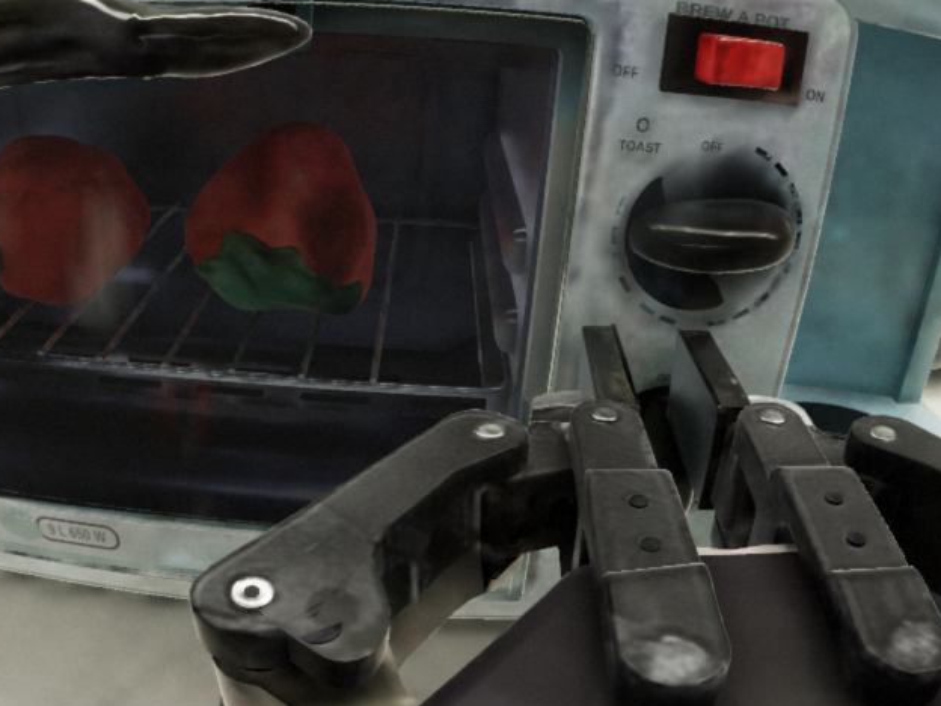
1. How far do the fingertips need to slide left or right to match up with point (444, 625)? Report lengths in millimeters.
left by 48 millimeters
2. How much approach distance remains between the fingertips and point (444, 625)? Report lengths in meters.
0.036 meters
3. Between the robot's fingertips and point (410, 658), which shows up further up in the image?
the robot's fingertips
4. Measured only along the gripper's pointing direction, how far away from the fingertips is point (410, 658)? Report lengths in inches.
0.8 inches
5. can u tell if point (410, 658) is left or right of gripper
left
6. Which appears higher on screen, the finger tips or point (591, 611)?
the finger tips
